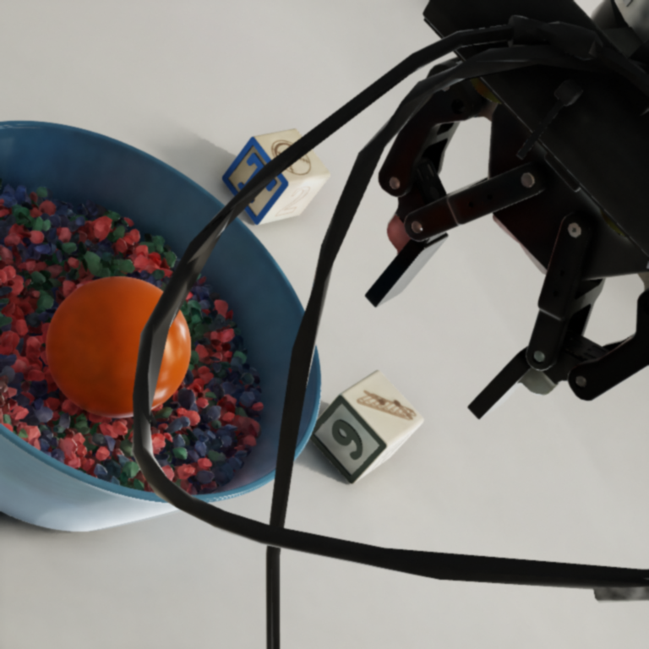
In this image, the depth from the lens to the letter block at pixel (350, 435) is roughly 80.7 cm.
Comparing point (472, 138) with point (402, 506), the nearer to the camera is point (402, 506).
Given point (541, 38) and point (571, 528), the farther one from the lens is point (571, 528).
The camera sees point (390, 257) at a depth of 93.5 cm.
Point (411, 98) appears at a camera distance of 57.7 cm.
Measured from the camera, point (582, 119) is 61.0 cm away.
